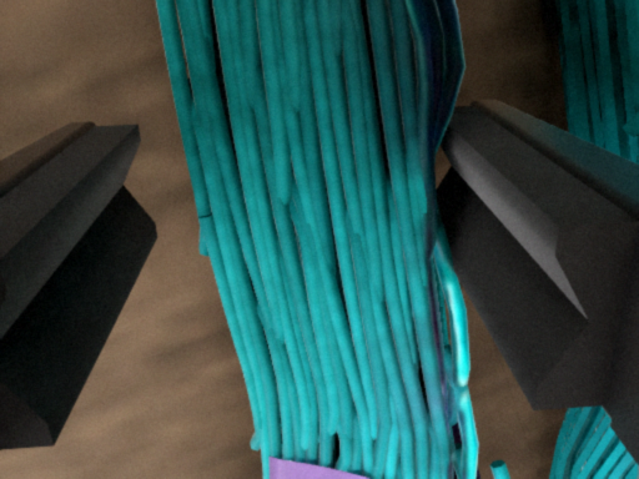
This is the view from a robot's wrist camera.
In the pointing direction, the distance still to close between the jaws and the spot at x=174, y=288 is 2.1 centimetres.
The side of the gripper that the spot at x=551, y=50 is on is the right.
To reach the spot at x=174, y=288, the hand has to go left.
